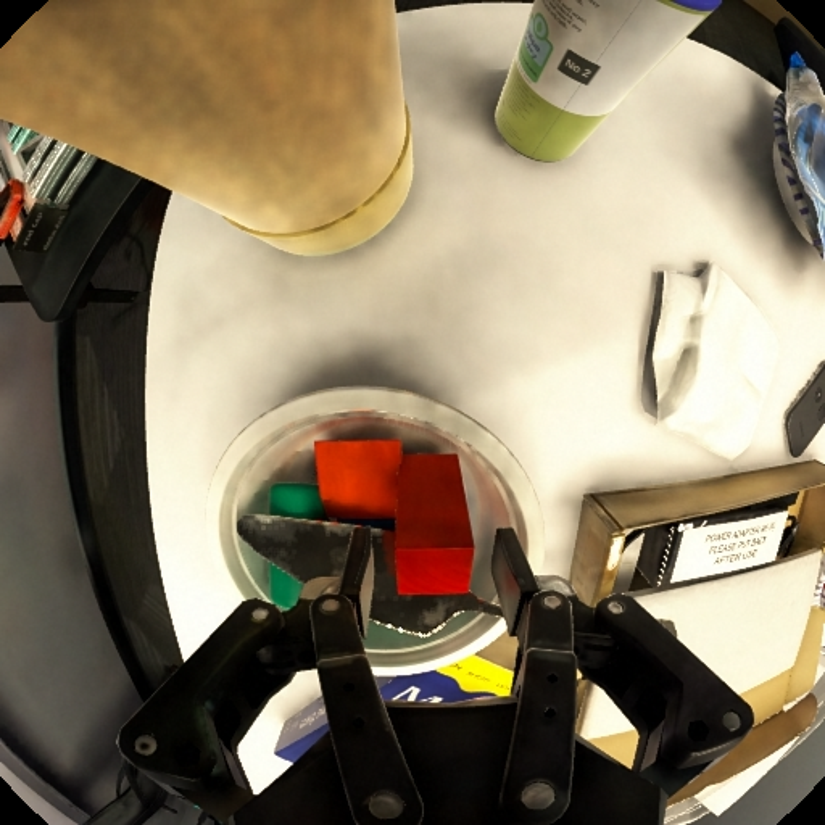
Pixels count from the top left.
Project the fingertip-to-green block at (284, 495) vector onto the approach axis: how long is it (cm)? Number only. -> 3.2
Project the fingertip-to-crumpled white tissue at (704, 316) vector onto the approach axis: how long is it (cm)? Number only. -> 5.8
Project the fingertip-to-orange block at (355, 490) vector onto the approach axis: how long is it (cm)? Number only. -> 3.8
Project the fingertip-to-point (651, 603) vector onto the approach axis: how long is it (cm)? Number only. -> 1.9
